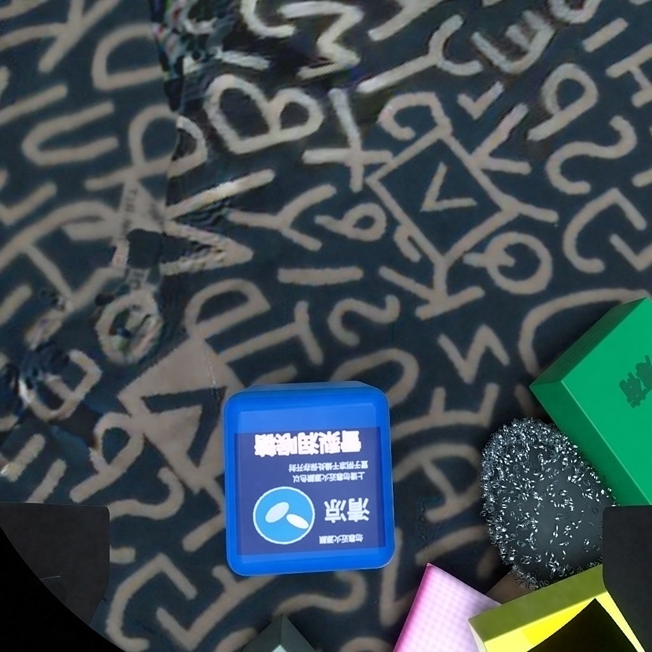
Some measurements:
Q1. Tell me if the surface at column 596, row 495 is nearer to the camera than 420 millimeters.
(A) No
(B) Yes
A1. B

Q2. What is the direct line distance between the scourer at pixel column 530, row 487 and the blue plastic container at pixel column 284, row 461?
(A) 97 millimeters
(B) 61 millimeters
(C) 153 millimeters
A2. A

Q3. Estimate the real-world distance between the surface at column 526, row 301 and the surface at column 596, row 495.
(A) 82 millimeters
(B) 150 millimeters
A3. A

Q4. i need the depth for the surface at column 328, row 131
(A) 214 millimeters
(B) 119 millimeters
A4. A

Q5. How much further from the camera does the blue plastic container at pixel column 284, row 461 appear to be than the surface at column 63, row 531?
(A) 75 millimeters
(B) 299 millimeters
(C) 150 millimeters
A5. A

